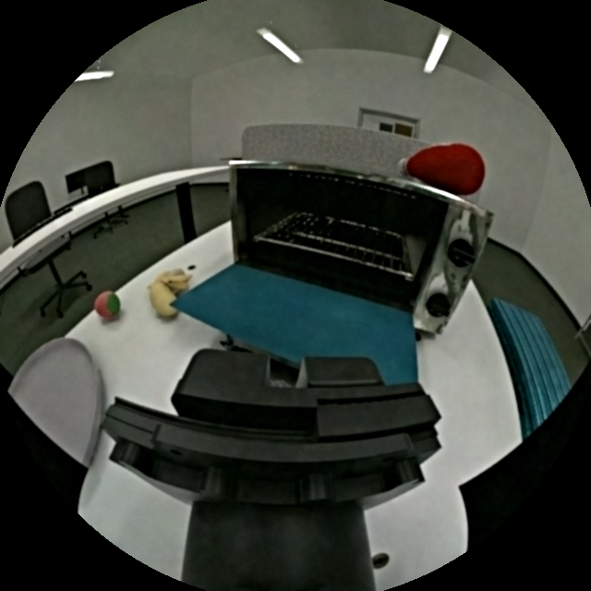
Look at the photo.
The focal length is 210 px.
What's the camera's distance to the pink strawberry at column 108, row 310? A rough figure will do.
26 centimeters
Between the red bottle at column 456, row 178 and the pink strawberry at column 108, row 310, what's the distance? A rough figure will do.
54 centimeters
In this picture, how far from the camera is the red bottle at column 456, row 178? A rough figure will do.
18 centimeters
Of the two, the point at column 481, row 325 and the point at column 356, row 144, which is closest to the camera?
the point at column 481, row 325
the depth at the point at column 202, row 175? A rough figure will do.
79 centimeters
